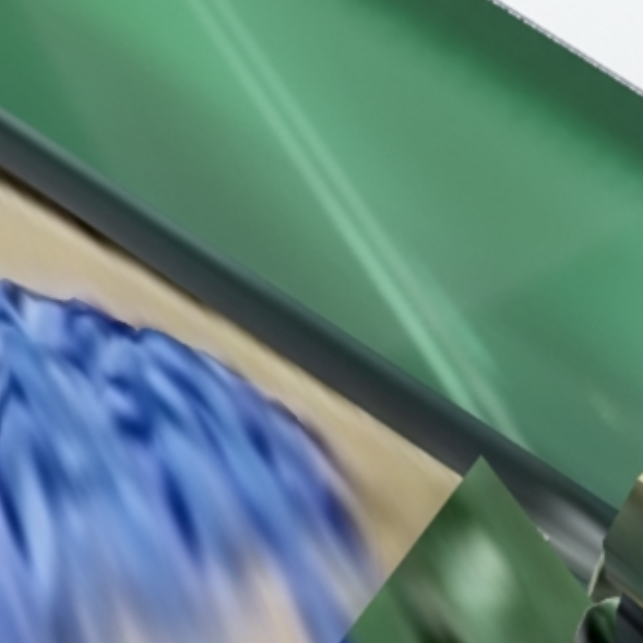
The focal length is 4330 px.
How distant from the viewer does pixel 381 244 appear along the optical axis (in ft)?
8.184

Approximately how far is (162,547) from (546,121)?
0.372m

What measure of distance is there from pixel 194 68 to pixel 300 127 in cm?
7.3

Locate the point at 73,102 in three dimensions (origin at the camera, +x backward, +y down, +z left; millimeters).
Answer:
(-2525, -128, 144)

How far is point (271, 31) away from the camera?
100.71 inches

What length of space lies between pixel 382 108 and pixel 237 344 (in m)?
0.192

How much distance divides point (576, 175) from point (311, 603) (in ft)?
1.088

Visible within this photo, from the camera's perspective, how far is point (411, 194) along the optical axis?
2.512 metres

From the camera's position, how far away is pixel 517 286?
2.488m

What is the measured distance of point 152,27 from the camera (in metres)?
2.553

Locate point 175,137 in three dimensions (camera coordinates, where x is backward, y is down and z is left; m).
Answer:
(-2.519, -0.107, 0.085)

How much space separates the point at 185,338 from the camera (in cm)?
243.3

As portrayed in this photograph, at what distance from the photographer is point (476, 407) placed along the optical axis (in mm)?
2449

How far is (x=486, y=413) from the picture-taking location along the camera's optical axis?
244.7 centimetres
